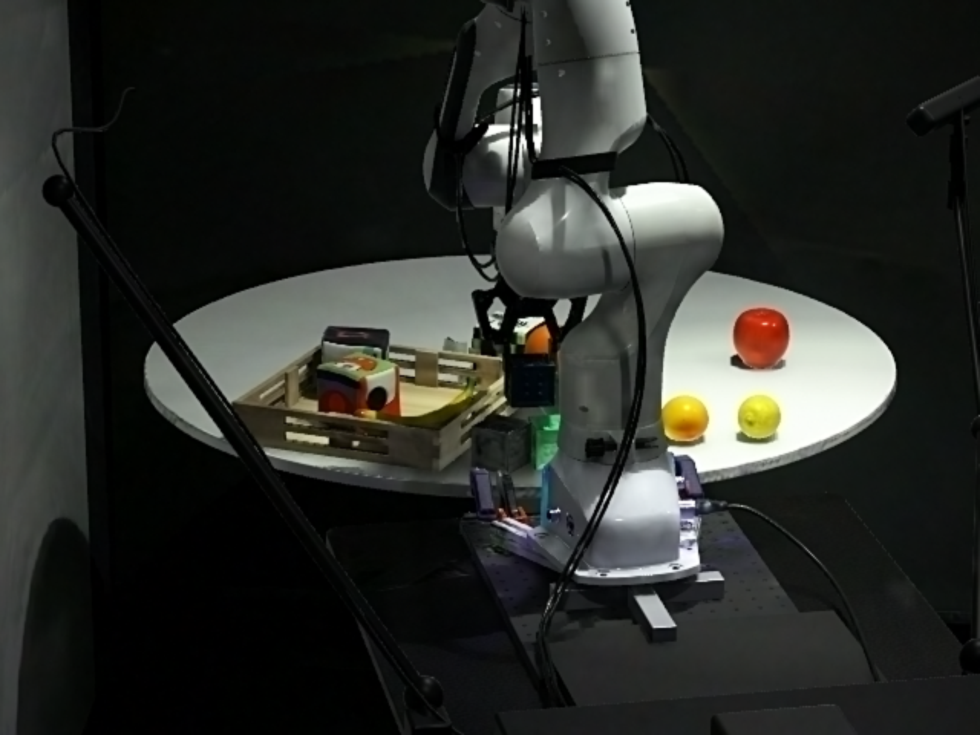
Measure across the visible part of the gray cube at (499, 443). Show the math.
Physical size ≈ 7.5 cm
Opposite edges: (471, 443), (531, 443)
Apparent size = 531 - 471 = 60 px
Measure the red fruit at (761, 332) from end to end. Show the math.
Physical size ≈ 7.9 cm
Opposite edges: (761, 308), (761, 367)
Apparent size = 367 - 308 = 59 px
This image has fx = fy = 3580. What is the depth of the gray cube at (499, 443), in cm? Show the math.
Depth = focal length × physical size / apparent size = 3580 × 7.5 / 60 = 447.5 cm
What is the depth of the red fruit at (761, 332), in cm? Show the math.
Depth = focal length × physical size / apparent size = 3580 × 7.9 / 59 = 479.4 cm
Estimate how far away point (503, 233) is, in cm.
375.9
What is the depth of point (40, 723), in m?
5.037
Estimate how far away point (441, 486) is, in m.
4.355
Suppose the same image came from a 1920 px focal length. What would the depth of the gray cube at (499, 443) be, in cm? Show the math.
Depth = focal length × physical size / apparent size = 1920 × 7.5 / 60 = 240.0 cm
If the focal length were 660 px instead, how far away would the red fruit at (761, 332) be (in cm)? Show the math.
Depth = focal length × physical size / apparent size = 660 × 7.9 / 59 = 88.4 cm
